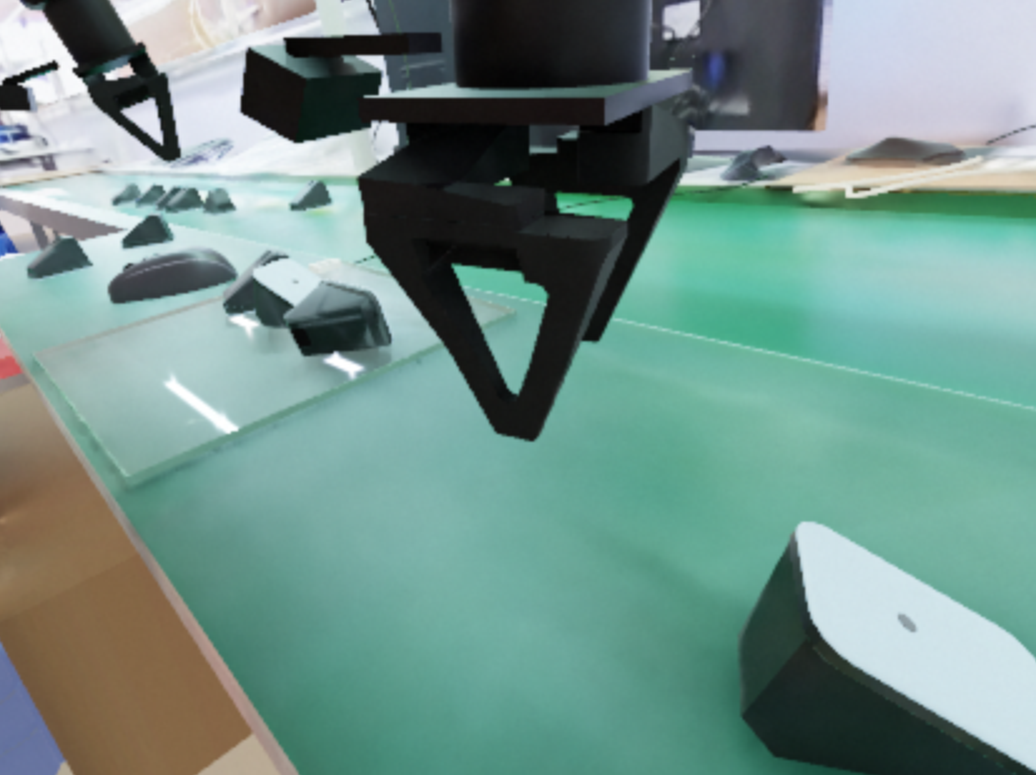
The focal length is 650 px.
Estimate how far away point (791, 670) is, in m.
0.148
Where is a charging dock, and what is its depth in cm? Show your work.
Position in the image: (362, 322)
Edge pixels: (286, 321), (383, 309)
Apparent size = √((383 − 286)² + (321 − 309)²) = 98 px
Physical size ≈ 6.8 cm
Depth = focal length × physical size / apparent size = 650 × 6.8 / 98 = 45.1 cm
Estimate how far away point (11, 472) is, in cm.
117.6
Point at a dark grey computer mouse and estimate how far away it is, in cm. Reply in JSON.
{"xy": [211, 272], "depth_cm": 68.2}
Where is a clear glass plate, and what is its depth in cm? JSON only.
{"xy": [257, 379], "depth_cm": 41.9}
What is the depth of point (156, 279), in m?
0.662
